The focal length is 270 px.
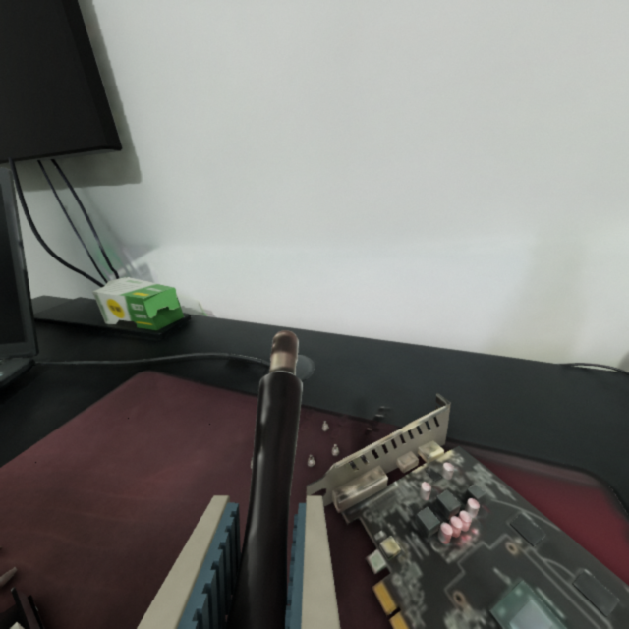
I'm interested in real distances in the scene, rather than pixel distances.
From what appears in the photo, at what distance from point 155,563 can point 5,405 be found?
280 mm

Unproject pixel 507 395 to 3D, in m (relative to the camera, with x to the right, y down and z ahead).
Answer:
(0.194, 0.081, 0.269)

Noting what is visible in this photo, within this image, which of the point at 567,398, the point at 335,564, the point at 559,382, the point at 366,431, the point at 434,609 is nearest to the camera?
the point at 434,609

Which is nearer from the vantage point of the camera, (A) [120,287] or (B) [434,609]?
(B) [434,609]

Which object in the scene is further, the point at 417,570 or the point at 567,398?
the point at 567,398

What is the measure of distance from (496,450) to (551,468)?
0.112ft

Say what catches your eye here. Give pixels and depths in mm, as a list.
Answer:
- grey computer component [460,526]: 154 mm
- dark cable [250,358]: 327 mm
- green white carton [165,304]: 403 mm

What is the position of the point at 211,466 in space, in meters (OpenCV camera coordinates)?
(-0.081, 0.119, 0.211)

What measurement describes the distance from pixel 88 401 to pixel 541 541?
1.308 feet

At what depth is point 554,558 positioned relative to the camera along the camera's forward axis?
0.478ft

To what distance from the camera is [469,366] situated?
315mm

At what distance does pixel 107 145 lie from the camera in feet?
1.351

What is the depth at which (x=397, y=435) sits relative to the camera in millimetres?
180

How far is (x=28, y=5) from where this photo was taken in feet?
1.165

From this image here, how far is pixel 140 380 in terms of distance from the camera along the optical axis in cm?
31.3

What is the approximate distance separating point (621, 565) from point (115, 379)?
0.447 meters

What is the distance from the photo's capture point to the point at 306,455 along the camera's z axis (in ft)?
0.709

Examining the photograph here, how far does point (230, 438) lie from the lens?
234mm
